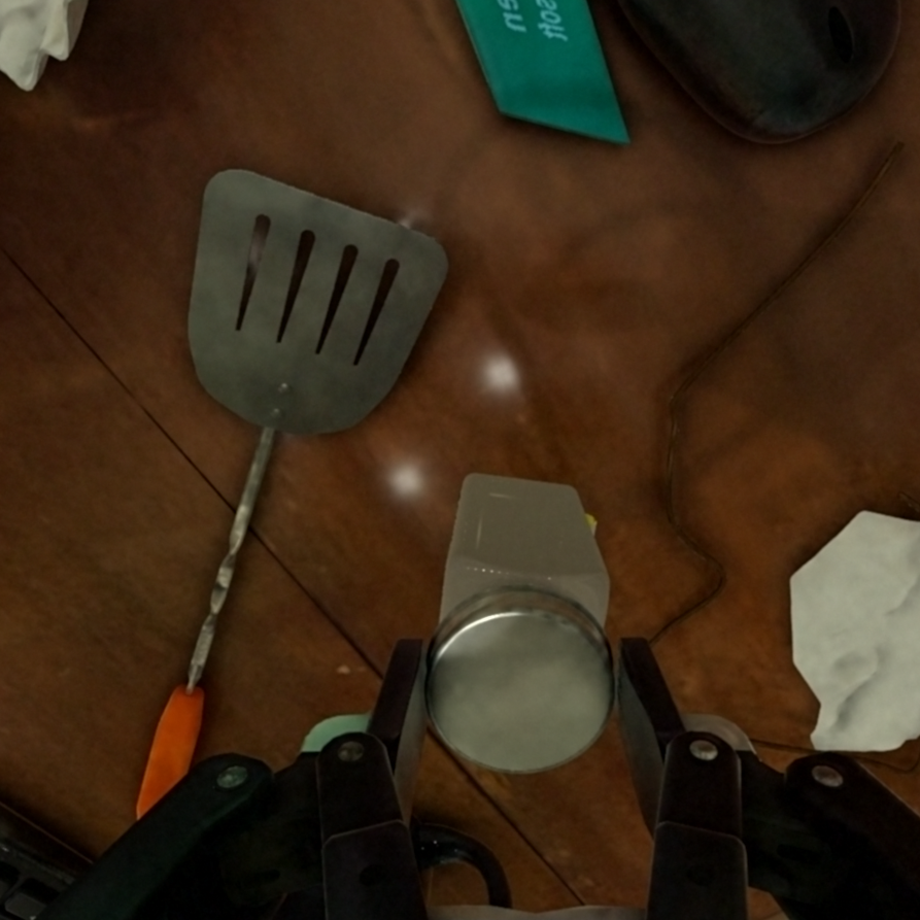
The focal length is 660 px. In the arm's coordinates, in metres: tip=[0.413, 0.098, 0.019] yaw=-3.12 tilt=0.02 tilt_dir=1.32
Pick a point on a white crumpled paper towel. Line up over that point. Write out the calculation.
White crumpled paper towel: at (891, 597)
Spot straight below the gripper: (515, 525)
Offset right in the picture: about 0.139 m
Offset up in the picture: about -0.024 m
Picture right, in the arm's axes = (cos(yaw), sin(yaw)) = (cos(-3.12), sin(-3.12)) = (-1.000, -0.022)
Picture up, in the arm's axes = (-sin(yaw), cos(yaw)) = (0.022, -1.000)
Move = offset right * picture right + offset up * picture up = 0.139 * (-1.000, -0.022) + (-0.024) * (0.022, -1.000) = (-0.140, 0.021) m
New position = tip + move = (0.413, 0.098) + (-0.140, 0.021) = (0.273, 0.119) m
Length of the move = sqrt((-0.140)^2 + 0.021^2) = 0.142 m
Lined up to begin with (within 0.02 m)? 0.142 >= 0.02, so no
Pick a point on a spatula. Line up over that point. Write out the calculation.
Spatula: at (324, 385)
Spot straight below the gripper: (515, 525)
Offset right in the picture: about -0.066 m
Offset up in the picture: about 0.052 m
Picture right, in the arm's axes = (cos(yaw), sin(yaw)) = (cos(-3.12), sin(-3.12)) = (-1.000, -0.022)
Picture up, in the arm's axes = (-sin(yaw), cos(yaw)) = (0.022, -1.000)
Move = offset right * picture right + offset up * picture up = -0.066 * (-1.000, -0.022) + 0.052 * (0.022, -1.000) = (0.067, -0.051) m
New position = tip + move = (0.413, 0.098) + (0.067, -0.051) = (0.480, 0.047) m
Length of the move = sqrt(0.067^2 + (-0.051)^2) = 0.084 m
Lined up to begin with (within 0.02 m)? 0.084 >= 0.02, so no
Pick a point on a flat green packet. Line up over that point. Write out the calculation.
Flat green packet: at (546, 46)
Spot straight below the gripper: (515, 525)
Offset right in the picture: about 0.009 m
Offset up in the picture: about 0.153 m
Picture right, in the arm's axes = (cos(yaw), sin(yaw)) = (cos(-3.12), sin(-3.12)) = (-1.000, -0.022)
Picture up, in the arm's axes = (-sin(yaw), cos(yaw)) = (0.022, -1.000)
Move = offset right * picture right + offset up * picture up = 0.009 * (-1.000, -0.022) + 0.153 * (0.022, -1.000) = (-0.006, -0.153) m
New position = tip + move = (0.413, 0.098) + (-0.006, -0.153) = (0.407, -0.055) m
Length of the move = sqrt((-0.006)^2 + (-0.153)^2) = 0.153 m
Lined up to begin with (within 0.02 m)? 0.153 >= 0.02, so no
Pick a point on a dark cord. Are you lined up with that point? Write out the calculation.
Dark cord: at (847, 220)
Spot straight below the gripper: (515, 525)
Offset right in the picture: about 0.109 m
Offset up in the picture: about 0.106 m
Picture right, in the arm's axes = (cos(yaw), sin(yaw)) = (cos(-3.12), sin(-3.12)) = (-1.000, -0.022)
Picture up, in the arm's axes = (-sin(yaw), cos(yaw)) = (0.022, -1.000)
Move = offset right * picture right + offset up * picture up = 0.109 * (-1.000, -0.022) + 0.106 * (0.022, -1.000) = (-0.107, -0.108) m
New position = tip + move = (0.413, 0.098) + (-0.107, -0.108) = (0.306, -0.010) m
Length of the move = sqrt((-0.107)^2 + (-0.108)^2) = 0.152 m
Lined up (within 0.02 m)? 0.152 >= 0.02, so no
